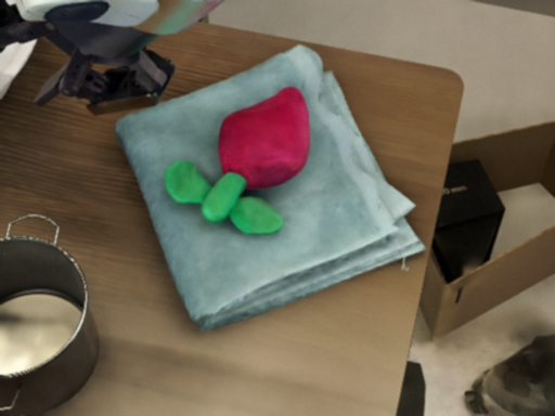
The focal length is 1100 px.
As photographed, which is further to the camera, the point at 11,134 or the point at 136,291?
the point at 11,134

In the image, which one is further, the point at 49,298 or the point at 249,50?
the point at 249,50

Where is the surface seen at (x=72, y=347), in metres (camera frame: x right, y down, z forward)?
(-0.123, 0.084, 0.658)

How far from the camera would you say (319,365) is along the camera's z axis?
0.71 meters

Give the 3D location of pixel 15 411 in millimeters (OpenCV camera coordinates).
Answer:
(-164, 127, 686)

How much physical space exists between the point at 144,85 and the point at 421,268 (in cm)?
22.6

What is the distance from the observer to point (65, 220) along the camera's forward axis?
2.530 feet

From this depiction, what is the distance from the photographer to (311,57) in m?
0.80

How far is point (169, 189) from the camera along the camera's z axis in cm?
74.4

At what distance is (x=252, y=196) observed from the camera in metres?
0.75

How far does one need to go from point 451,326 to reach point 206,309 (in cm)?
78.7

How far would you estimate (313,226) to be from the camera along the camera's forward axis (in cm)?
74.3

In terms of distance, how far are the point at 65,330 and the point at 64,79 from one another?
16.5cm

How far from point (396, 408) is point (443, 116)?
0.24 metres

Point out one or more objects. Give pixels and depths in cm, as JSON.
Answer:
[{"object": "beetroot plushie", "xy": [280, 142], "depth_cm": 72.7}]

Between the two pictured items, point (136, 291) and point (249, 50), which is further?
point (249, 50)

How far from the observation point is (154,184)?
0.76 meters

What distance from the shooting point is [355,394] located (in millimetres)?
700
